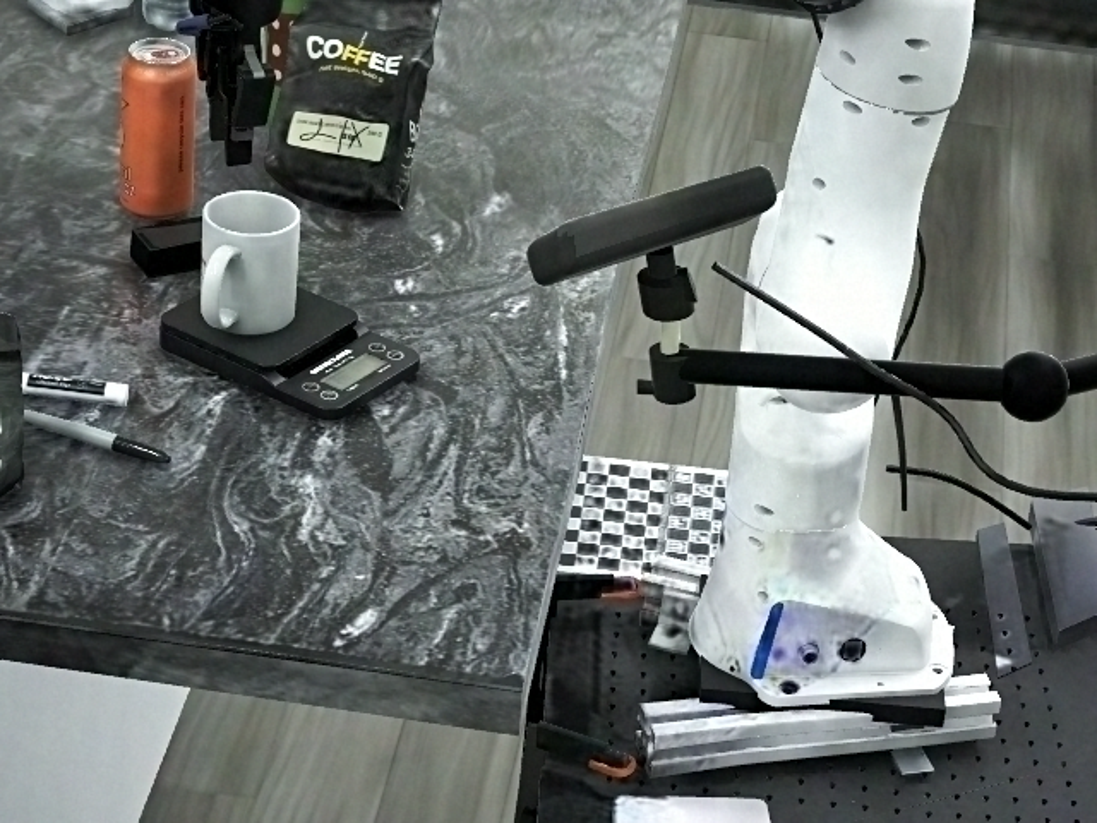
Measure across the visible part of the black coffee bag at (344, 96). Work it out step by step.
True size ≈ 13.2 cm
Edges: (281, 84), (422, 111)
Size in the image = √((422 − 281)² + (111 − 84)²) = 144 px
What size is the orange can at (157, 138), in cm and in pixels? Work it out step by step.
True size ≈ 16.3 cm
Edges: (155, 219), (160, 38)
Size in the image = √((160 − 155)² + (219 − 38)²) = 181 px
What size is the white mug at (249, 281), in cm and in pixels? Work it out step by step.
True size ≈ 12.4 cm
Edges: (248, 334), (252, 190)
Size in the image = √((252 − 248)² + (334 − 190)²) = 144 px
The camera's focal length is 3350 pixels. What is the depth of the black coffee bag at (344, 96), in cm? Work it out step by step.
Distance from the camera = focal length × true size ÷ size in the image = 3350 × 13.2 ÷ 144 = 307.1 cm
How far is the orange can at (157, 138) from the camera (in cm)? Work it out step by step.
Distance from the camera = focal length × true size ÷ size in the image = 3350 × 16.3 ÷ 181 = 301.7 cm
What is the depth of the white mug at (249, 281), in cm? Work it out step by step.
Distance from the camera = focal length × true size ÷ size in the image = 3350 × 12.4 ÷ 144 = 288.5 cm
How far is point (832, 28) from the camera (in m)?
2.532
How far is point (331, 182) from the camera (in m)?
3.064
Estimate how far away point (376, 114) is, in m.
3.049
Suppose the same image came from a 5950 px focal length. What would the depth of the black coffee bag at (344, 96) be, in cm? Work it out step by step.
Distance from the camera = focal length × true size ÷ size in the image = 5950 × 13.2 ÷ 144 = 545.4 cm
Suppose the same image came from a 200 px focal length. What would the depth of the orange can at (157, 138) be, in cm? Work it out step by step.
Distance from the camera = focal length × true size ÷ size in the image = 200 × 16.3 ÷ 181 = 18.0 cm
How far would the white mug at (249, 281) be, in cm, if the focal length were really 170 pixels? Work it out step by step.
Distance from the camera = focal length × true size ÷ size in the image = 170 × 12.4 ÷ 144 = 14.6 cm
